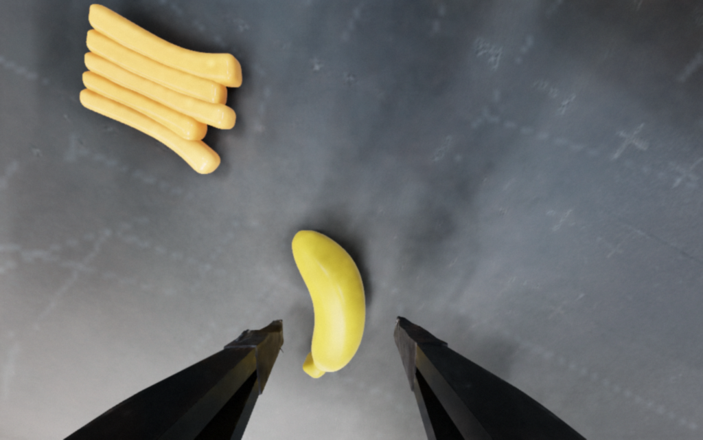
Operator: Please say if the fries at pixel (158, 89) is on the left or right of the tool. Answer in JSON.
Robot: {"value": "left"}
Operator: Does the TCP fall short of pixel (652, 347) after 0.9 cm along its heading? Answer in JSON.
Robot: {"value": true}
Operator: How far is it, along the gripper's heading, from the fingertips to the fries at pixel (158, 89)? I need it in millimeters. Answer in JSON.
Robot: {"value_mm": 13}
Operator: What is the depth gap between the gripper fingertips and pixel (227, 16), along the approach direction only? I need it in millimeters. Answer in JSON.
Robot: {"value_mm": 24}
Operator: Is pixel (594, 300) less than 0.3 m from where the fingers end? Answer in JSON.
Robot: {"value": true}
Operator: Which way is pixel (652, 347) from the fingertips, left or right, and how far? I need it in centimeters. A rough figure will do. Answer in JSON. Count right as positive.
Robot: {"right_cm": 21}
